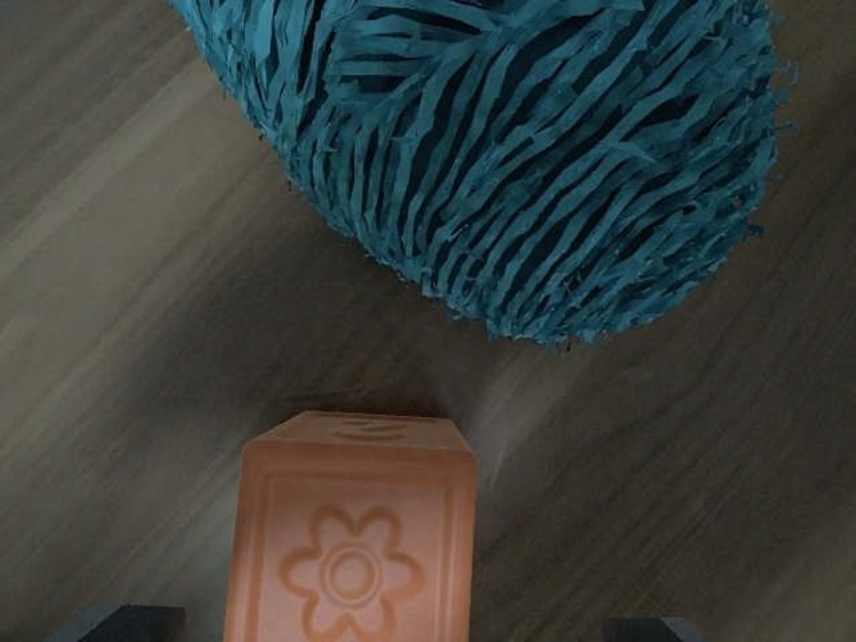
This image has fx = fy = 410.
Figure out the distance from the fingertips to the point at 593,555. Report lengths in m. Around 0.097 metres.
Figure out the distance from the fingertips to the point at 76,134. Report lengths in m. Around 0.193 metres.
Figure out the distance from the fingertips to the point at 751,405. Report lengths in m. Around 0.152 metres.
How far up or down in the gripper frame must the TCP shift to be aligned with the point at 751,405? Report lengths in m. 0.039 metres up.
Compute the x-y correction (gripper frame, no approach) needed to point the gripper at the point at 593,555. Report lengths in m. 0.067 metres right, 0.013 metres down.
